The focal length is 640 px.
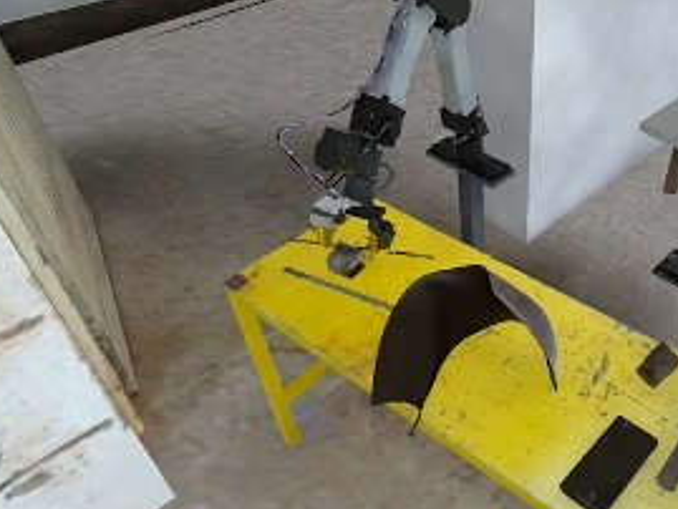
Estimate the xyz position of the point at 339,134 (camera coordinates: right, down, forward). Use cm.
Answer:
(0.6, -19.9, 108.8)

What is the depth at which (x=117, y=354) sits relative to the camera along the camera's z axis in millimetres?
1644

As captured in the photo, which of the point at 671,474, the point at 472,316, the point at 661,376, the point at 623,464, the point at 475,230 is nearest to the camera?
the point at 671,474

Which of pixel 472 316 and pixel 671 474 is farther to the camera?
pixel 472 316

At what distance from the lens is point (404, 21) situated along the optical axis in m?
1.10

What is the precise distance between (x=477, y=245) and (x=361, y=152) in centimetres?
56.6

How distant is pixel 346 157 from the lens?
1.10 m

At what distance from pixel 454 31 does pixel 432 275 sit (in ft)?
1.66

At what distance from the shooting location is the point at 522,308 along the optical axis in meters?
0.88

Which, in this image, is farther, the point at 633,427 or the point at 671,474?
the point at 633,427

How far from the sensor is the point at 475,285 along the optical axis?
967 millimetres

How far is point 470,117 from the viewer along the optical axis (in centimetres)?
131.0

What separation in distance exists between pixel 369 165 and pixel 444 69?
26.9 centimetres

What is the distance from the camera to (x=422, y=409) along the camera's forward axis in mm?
939

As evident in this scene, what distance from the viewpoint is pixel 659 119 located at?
1.69 m

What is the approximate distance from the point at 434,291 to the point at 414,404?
6.91 inches

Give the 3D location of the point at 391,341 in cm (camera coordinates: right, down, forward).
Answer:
(7.8, 12.2, 92.3)

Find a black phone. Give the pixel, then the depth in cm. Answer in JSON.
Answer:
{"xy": [621, 444], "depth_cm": 81.6}
